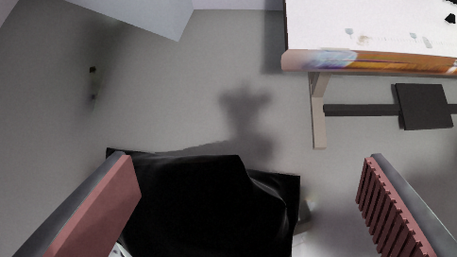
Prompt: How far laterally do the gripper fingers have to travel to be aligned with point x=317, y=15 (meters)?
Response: Approximately 0.081 m to the right.

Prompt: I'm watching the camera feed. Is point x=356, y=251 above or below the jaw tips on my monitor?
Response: In the picture, point x=356, y=251 is below the jaw tips.

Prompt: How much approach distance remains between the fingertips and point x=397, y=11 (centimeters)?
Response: That'd be 27.9 cm.

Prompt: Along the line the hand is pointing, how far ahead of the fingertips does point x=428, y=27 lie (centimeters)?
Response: I'd say 25.8 cm.

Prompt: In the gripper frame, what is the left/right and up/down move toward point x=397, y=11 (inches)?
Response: Move 8.3 in to the right and 2.6 in up.

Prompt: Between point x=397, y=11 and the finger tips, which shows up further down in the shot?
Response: The finger tips are further down in the shot.

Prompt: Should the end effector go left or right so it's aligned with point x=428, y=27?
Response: Right, that's it.

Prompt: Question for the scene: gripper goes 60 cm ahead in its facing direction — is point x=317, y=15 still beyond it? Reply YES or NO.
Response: NO.

